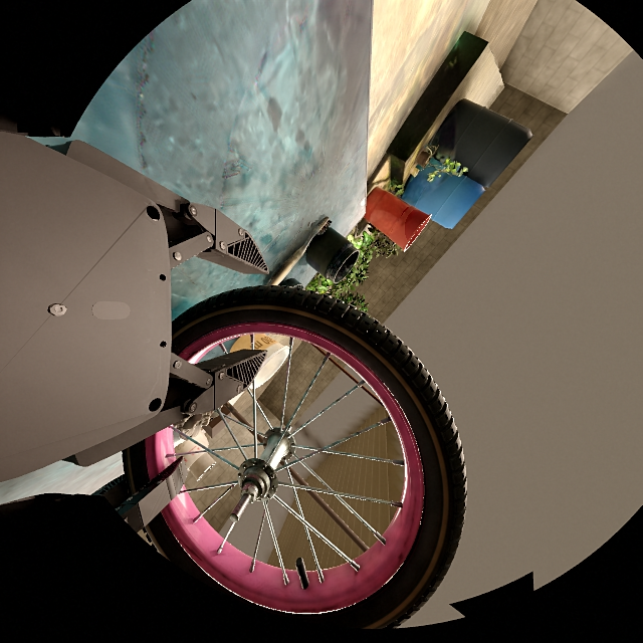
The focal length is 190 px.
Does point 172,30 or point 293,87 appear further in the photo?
point 293,87

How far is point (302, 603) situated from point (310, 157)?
0.508 meters

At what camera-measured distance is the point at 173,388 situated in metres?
0.102

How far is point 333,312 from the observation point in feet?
0.600

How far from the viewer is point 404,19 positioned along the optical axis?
1058mm

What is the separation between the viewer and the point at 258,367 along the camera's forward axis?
17.2 cm

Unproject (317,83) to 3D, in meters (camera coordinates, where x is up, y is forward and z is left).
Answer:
(0.225, 0.184, 0.003)

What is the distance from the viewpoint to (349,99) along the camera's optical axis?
0.222m

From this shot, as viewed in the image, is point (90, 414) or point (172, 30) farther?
point (172, 30)

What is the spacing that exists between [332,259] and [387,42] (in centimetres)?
161.0

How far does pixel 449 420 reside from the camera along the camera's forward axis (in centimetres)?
17.7

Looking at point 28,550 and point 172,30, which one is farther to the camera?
point 172,30

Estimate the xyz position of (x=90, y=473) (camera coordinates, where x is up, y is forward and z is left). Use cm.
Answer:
(-24.1, 30.7, 36.5)

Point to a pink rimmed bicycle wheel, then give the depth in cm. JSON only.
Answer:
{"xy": [370, 599], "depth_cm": 19.4}

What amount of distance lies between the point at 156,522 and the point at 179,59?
436mm

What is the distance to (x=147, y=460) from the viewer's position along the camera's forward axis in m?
0.242

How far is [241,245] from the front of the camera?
14.2cm

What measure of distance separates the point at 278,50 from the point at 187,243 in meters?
0.176
